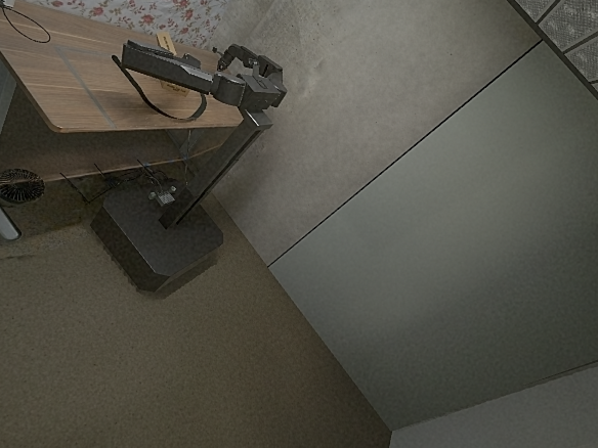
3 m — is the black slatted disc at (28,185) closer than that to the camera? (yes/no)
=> Yes
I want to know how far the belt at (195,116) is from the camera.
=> 1.75 m
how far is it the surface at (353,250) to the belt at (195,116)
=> 1.44 m
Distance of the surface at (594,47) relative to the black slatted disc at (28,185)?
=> 2.79 m
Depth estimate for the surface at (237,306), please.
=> 2.35 m
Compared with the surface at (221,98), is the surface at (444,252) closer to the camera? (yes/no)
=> No
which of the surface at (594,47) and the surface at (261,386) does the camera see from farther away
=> The surface at (261,386)
